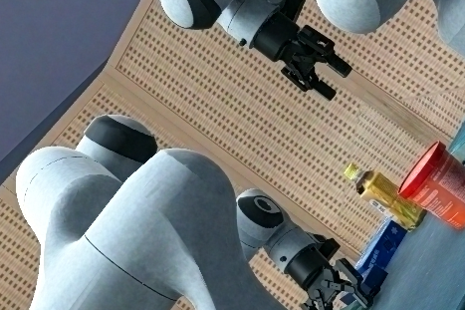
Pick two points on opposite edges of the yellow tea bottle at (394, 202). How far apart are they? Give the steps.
True span ≈ 18.0 cm
Edges: (355, 173), (421, 222)
Span in the image = √((421 − 355)² + (222 − 173)²) = 82 px
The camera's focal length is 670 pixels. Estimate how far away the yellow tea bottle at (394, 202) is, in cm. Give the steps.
Depth = focal length × true span ÷ span in the image = 670 × 18.0 ÷ 82 = 147.1 cm
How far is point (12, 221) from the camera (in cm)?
203.7
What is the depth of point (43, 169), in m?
0.76
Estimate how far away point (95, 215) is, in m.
0.71
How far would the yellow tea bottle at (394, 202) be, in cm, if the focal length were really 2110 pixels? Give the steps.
Depth = focal length × true span ÷ span in the image = 2110 × 18.0 ÷ 82 = 463.2 cm
